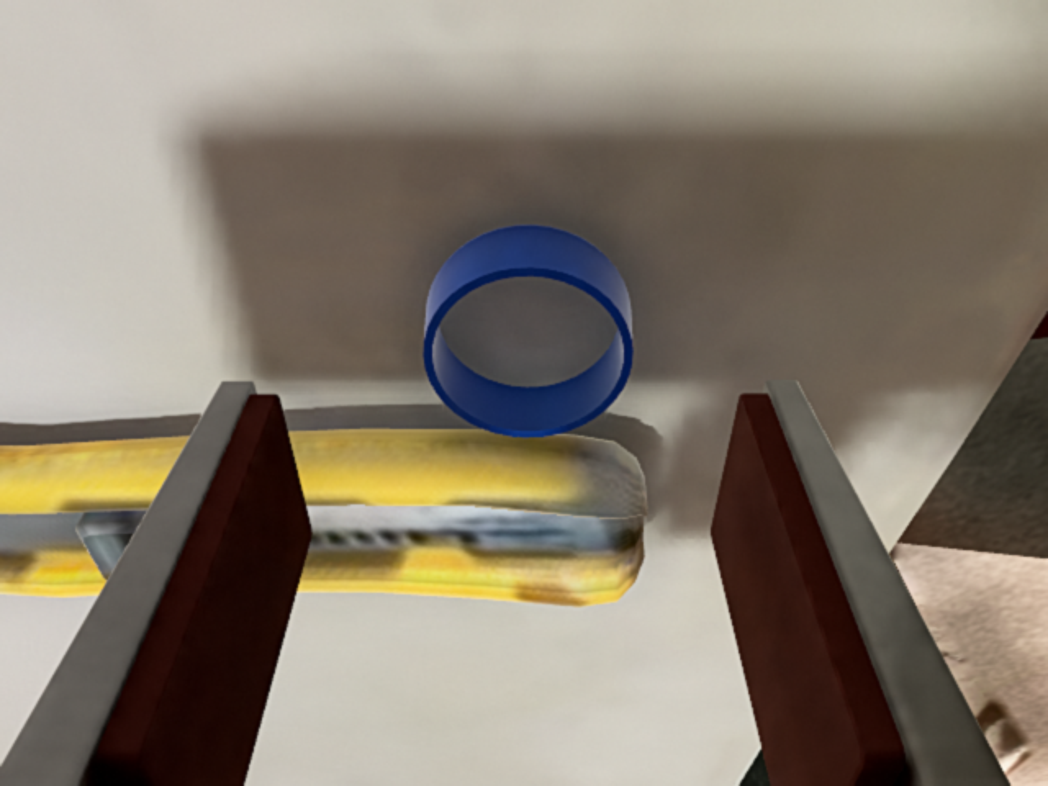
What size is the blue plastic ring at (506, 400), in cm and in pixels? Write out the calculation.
Actual size ≈ 3.4 cm
Opposite edges: (528, 224), (528, 437)
Apparent size = 437 - 224 = 213 px
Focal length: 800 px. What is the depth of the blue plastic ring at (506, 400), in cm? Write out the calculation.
Distance = focal length · actual size / apparent size = 800 · 3.4 / 213 = 12.8 cm
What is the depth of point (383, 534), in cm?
14.7
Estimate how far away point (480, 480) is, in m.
0.131
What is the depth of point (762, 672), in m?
0.080
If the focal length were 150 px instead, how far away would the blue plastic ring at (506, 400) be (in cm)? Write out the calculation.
Distance = focal length · actual size / apparent size = 150 · 3.4 / 213 = 2.4 cm
